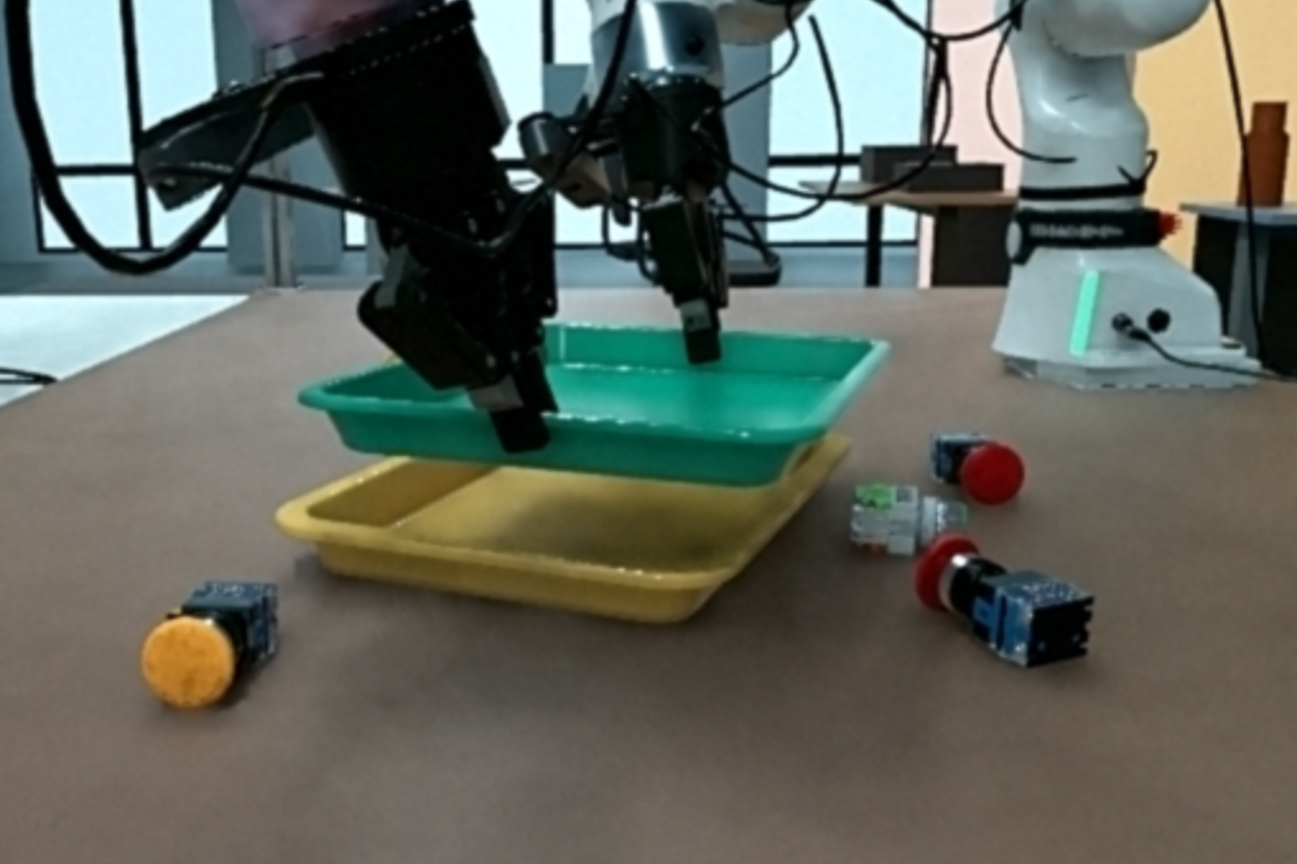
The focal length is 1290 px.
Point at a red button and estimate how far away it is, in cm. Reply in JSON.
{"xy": [987, 462], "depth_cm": 81.6}
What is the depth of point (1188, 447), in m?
0.962
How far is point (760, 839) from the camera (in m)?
0.440
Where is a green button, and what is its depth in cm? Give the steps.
Location: (882, 531)
Opposite edges: (853, 516), (965, 525)
Size in the image = √((965 - 853)² + (525 - 516)²) = 112 px
True size ≈ 6.1 cm
Distance = focal length × true size / size in the image = 1290 × 6.1 / 112 = 70.3 cm
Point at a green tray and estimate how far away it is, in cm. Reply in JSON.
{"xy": [747, 409], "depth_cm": 71.8}
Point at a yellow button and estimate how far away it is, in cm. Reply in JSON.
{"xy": [194, 663], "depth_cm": 54.1}
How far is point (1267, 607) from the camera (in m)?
0.643
